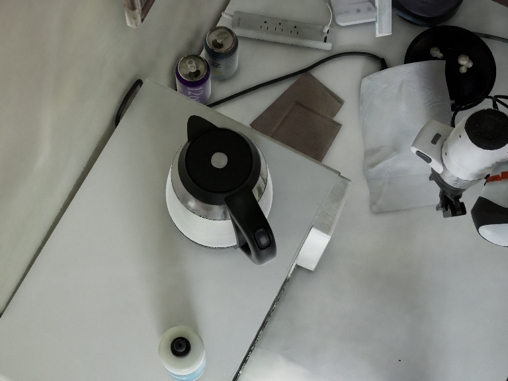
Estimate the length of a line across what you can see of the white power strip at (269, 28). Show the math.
Physical size ~ 20.4 cm
Edge pixels: (231, 22), (332, 39)
Size in pixels = sqrt((332 - 231)**2 + (39 - 22)**2) = 102 px
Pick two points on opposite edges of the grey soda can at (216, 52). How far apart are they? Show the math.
Physical size ~ 6.5 cm
Edge pixels: (203, 52), (237, 52)
Size in pixels = 237 - 203 = 34 px
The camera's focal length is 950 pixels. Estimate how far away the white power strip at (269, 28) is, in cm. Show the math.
Depth = focal length * physical size / size in pixels = 950 * 20.4 / 102 = 190.0 cm
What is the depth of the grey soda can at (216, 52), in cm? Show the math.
Depth = focal length * physical size / size in pixels = 950 * 6.5 / 34 = 181.6 cm
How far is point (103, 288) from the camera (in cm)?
145.8
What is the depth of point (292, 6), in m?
1.948
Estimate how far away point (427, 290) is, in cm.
179.1
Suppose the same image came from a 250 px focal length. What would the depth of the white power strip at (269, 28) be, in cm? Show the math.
Depth = focal length * physical size / size in pixels = 250 * 20.4 / 102 = 50.0 cm
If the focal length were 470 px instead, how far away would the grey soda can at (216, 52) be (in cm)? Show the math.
Depth = focal length * physical size / size in pixels = 470 * 6.5 / 34 = 89.9 cm
